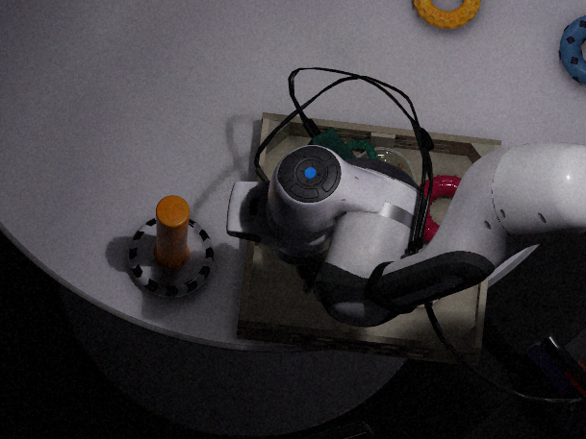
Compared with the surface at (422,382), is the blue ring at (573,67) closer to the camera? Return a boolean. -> True
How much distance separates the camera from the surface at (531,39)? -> Around 4.74m.
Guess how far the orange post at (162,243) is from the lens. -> Around 4.52m.
